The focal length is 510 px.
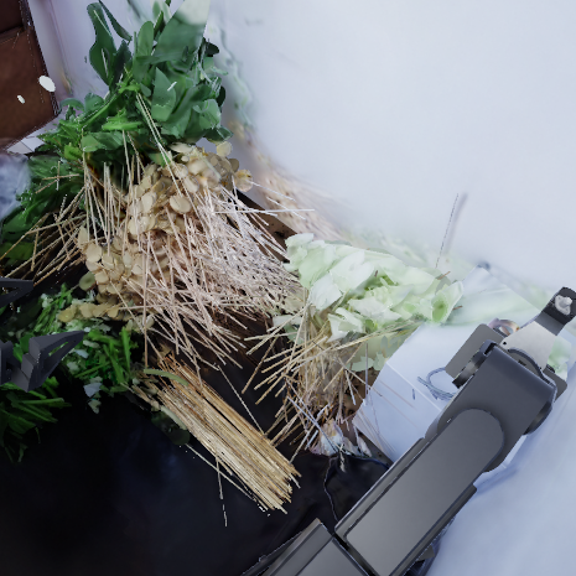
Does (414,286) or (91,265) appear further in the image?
(91,265)

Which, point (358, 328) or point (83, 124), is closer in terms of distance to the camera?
point (358, 328)

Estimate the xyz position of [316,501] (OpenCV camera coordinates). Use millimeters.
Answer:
(43, 317, 735)

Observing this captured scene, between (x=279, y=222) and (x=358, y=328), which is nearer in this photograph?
(x=358, y=328)

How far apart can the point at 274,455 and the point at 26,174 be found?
0.690 meters

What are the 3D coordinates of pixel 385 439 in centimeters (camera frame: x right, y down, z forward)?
(14.9, 23.1, 75.9)

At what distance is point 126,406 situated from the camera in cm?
79.0

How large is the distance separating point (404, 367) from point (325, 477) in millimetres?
236

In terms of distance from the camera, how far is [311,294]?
78.3cm

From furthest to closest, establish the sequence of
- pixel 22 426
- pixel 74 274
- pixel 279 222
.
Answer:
pixel 279 222 → pixel 74 274 → pixel 22 426

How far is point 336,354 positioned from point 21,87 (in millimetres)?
850

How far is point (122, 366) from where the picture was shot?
811 mm

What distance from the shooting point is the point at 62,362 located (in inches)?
31.87

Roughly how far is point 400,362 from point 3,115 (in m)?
0.936

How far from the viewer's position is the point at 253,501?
726 mm

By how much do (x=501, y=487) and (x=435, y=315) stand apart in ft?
0.759

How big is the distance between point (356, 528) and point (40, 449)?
0.561 m

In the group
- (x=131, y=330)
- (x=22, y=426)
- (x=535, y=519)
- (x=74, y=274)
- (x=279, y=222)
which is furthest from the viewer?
(x=279, y=222)

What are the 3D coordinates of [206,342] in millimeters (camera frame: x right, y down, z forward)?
(-140, 95, 874)

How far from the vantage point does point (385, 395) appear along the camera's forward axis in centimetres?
69.2

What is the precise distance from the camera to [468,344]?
0.524 metres

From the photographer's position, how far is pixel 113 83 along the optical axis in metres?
0.886

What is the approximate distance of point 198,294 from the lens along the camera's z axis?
795mm
